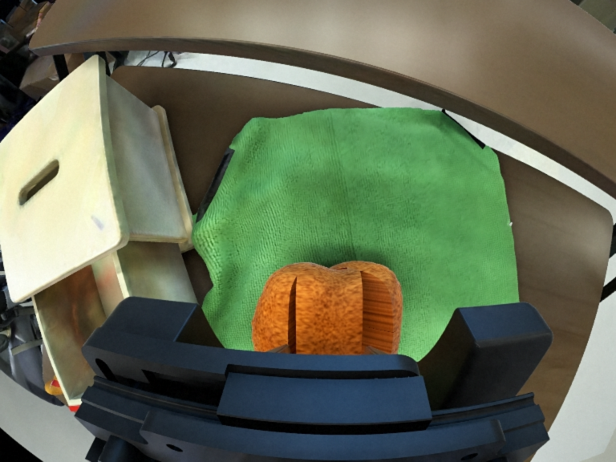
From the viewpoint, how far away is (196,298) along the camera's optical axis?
0.819 feet

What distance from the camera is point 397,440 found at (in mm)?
29

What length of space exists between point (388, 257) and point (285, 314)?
0.341 feet

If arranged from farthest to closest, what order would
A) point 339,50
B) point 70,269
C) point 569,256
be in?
point 569,256, point 70,269, point 339,50

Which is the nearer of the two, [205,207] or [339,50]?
[339,50]

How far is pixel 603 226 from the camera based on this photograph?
217mm

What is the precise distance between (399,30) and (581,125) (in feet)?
0.367

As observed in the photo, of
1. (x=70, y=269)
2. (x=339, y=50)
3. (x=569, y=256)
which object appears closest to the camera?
(x=339, y=50)

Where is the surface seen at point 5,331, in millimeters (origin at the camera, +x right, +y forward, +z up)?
(-928, 538, -309)

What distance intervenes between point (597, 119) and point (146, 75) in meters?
0.401

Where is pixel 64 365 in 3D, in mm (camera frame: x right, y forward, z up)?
(-195, 166, -108)

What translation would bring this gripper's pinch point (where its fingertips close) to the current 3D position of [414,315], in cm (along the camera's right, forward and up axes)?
(7.7, 7.5, -0.3)

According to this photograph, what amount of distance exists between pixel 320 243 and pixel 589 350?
1.430 meters

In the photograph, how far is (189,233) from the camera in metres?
0.244

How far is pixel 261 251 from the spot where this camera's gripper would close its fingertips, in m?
0.111

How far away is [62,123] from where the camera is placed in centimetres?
15.3

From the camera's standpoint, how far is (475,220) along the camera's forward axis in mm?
229

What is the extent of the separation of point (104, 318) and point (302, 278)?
21.4 cm

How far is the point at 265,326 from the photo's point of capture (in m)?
0.181

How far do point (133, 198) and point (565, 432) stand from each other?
1734 millimetres

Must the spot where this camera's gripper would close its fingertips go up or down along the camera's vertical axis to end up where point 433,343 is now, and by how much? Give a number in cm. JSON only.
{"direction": "down", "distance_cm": 2.9}

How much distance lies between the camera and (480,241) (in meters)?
0.227

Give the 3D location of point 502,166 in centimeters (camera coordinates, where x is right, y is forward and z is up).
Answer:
(18.1, 23.3, 6.0)

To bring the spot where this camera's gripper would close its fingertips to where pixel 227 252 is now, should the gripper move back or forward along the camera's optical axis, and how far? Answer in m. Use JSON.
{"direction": "forward", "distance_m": 0.083}

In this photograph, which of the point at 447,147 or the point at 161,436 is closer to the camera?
the point at 161,436

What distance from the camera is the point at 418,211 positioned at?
235mm

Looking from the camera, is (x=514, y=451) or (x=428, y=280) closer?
(x=514, y=451)
